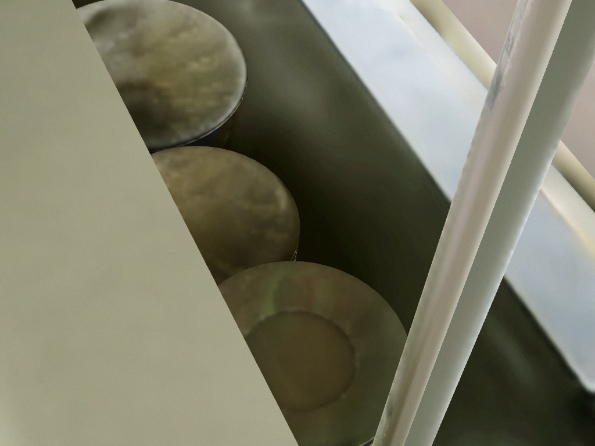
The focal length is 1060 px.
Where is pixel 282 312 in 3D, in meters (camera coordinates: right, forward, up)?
(-0.009, 0.641, -0.054)

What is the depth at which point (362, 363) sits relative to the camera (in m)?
0.621

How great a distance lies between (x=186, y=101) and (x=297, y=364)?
35.2 centimetres

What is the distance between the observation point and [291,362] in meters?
0.620

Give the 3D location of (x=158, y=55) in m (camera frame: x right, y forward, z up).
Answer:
(-0.122, 0.936, 0.147)

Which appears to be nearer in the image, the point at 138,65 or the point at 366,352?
the point at 366,352

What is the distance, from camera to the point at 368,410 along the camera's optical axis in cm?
59.9

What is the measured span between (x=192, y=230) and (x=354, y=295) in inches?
5.52

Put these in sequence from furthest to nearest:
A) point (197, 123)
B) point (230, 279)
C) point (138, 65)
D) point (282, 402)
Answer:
point (138, 65), point (197, 123), point (230, 279), point (282, 402)

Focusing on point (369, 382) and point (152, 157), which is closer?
point (369, 382)

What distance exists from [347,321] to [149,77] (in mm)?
370

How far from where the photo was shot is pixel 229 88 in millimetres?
893

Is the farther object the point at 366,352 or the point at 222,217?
the point at 222,217

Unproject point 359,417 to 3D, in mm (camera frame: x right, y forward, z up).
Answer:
(35, 595, -109)

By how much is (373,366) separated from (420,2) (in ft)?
1.592

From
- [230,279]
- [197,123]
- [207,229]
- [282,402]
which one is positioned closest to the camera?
[282,402]

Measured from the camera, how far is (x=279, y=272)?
0.652 meters

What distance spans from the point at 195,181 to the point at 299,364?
188 millimetres

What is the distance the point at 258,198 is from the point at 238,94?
166 mm

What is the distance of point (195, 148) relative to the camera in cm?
76.0

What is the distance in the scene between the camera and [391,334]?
0.631 meters

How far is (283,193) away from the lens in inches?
29.16

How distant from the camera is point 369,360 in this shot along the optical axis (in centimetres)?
62.2
